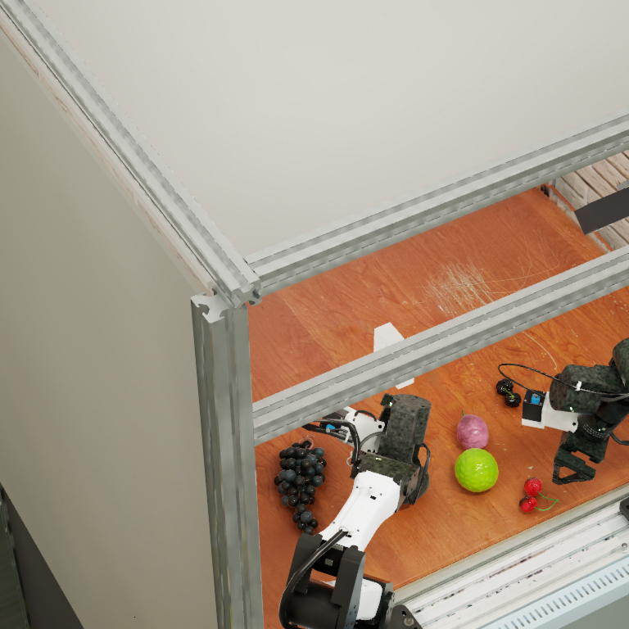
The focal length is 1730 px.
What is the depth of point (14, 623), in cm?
366.4
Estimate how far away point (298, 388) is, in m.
1.745
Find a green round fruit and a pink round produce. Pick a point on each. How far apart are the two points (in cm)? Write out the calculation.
Green round fruit: pixel (483, 473), depth ≈ 283.1 cm
Pink round produce: pixel (470, 432), depth ≈ 290.7 cm
Offset in the image plane ≈ 6.4 cm
Depth offset = 290.7 - 283.1 = 7.6 cm
Total distance = √(offset in the image plane² + depth offset²) = √(6.4² + 7.6²) = 9.9 cm
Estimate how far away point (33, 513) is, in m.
2.855
